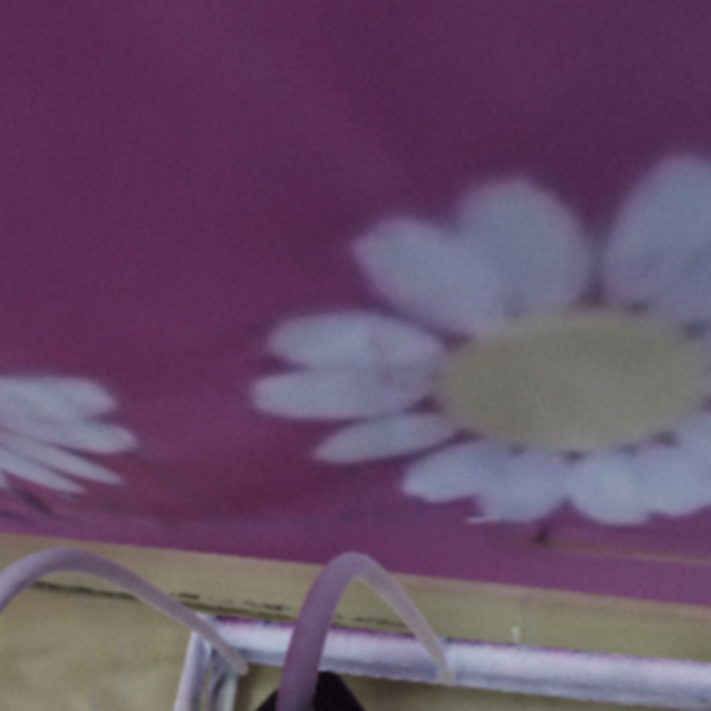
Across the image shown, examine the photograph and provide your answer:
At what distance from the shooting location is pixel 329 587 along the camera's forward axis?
0.101 m

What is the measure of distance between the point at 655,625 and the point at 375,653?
0.423 ft

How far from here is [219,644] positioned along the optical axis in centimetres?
23.7

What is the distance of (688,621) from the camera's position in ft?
0.971

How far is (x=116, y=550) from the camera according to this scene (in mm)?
364

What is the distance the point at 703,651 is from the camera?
28.9 centimetres

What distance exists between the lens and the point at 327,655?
0.245m

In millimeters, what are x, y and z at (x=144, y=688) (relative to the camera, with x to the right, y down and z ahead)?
(-97, 154, 321)

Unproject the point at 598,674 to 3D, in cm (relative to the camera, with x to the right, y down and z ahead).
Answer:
(7.7, 10.2, 22.8)

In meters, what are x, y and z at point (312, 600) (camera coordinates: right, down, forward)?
(-0.006, 0.034, 0.098)

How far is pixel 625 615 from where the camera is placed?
0.302 meters

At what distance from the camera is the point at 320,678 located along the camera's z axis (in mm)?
96

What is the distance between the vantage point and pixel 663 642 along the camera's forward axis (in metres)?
0.293
